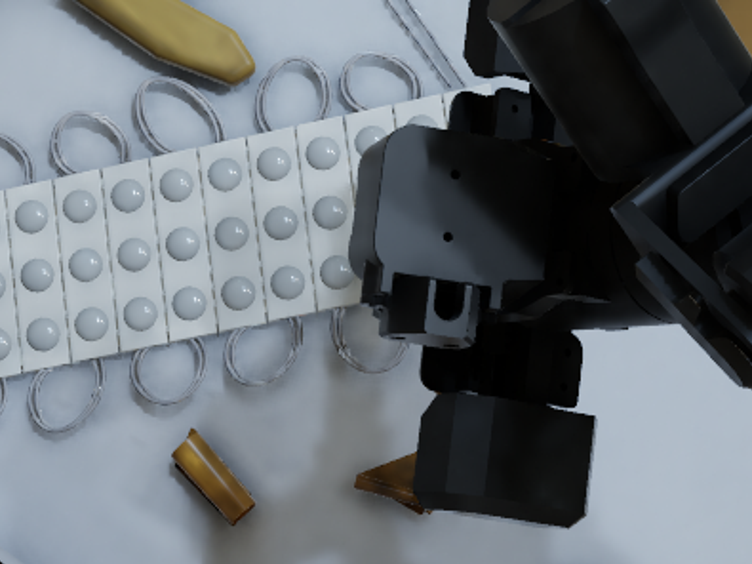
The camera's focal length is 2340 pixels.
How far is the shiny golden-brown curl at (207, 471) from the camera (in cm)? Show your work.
True span ≈ 3.8 cm
Opposite edges: (181, 444), (247, 513)
Apparent span = √((247 - 181)² + (513 - 444)²) = 95 px
Distance = focal length × true span / apparent span = 2340 × 3.8 / 95 = 93.6 cm
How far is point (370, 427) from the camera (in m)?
0.944
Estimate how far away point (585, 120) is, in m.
0.681
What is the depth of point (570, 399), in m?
0.806
